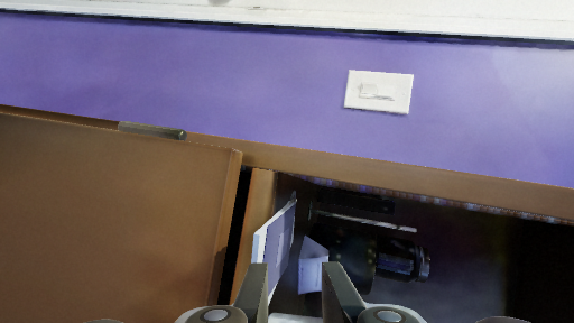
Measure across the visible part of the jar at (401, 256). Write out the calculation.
True span ≈ 6.4 cm
Edge pixels: (397, 281), (405, 238)
Span in the image = √((405 − 397)² + (281 − 238)²) = 44 px
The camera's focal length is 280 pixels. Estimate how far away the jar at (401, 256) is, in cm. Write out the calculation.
Distance = focal length × true span ÷ span in the image = 280 × 6.4 ÷ 44 = 40.7 cm
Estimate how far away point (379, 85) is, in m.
0.562
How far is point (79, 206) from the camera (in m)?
0.174
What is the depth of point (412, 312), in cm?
6.5
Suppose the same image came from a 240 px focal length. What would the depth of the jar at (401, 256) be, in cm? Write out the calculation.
Distance = focal length × true span ÷ span in the image = 240 × 6.4 ÷ 44 = 34.9 cm
